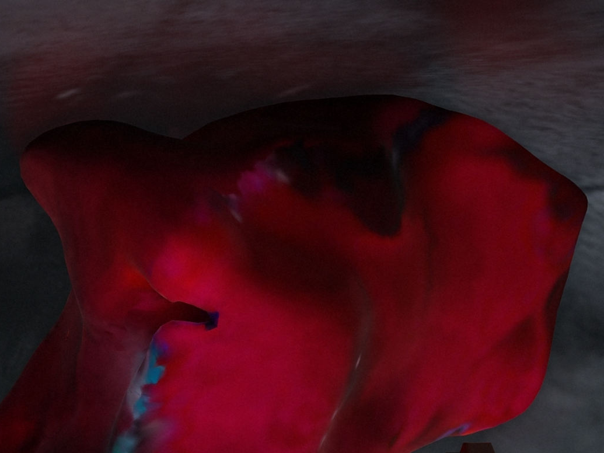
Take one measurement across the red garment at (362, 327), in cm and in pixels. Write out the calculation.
Real size: about 10.3 cm
Endpoints: (51, 327), (554, 327)
Size in pixels = 554 - 51 = 503 px
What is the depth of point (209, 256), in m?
0.093
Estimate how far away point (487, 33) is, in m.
0.090
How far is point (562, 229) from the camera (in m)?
0.146
